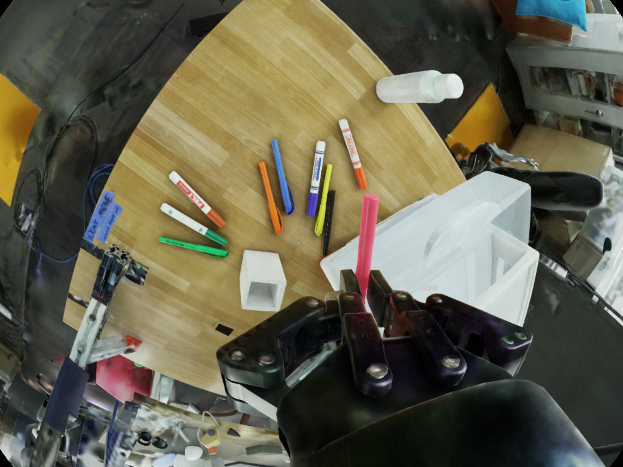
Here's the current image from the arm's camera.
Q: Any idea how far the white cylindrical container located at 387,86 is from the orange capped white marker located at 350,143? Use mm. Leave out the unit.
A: 123
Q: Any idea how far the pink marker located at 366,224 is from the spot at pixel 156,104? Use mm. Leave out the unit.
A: 395
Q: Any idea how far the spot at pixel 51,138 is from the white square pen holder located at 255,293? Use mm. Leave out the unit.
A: 1346
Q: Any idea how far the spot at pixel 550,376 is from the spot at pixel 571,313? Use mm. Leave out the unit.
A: 310
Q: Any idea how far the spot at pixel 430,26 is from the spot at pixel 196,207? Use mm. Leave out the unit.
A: 1539
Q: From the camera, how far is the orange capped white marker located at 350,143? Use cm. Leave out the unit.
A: 43.6
